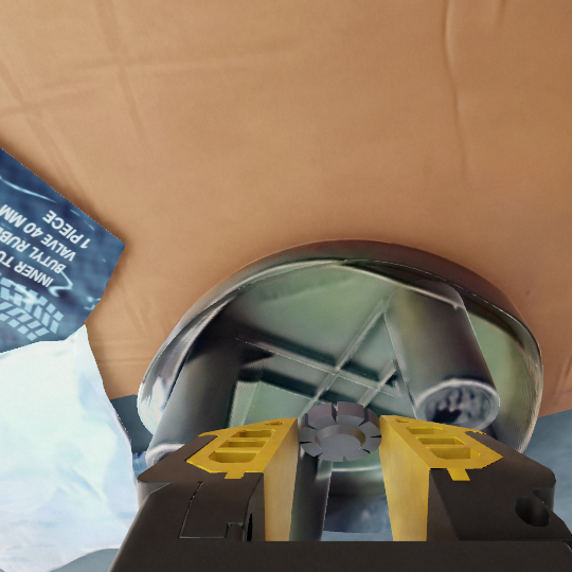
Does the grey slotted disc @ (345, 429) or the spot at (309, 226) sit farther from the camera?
the spot at (309, 226)
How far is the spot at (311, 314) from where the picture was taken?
32.3 centimeters
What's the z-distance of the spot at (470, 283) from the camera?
26.4 centimeters
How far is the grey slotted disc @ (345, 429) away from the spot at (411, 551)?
7.6 centimeters
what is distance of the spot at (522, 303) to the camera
31.2 centimeters
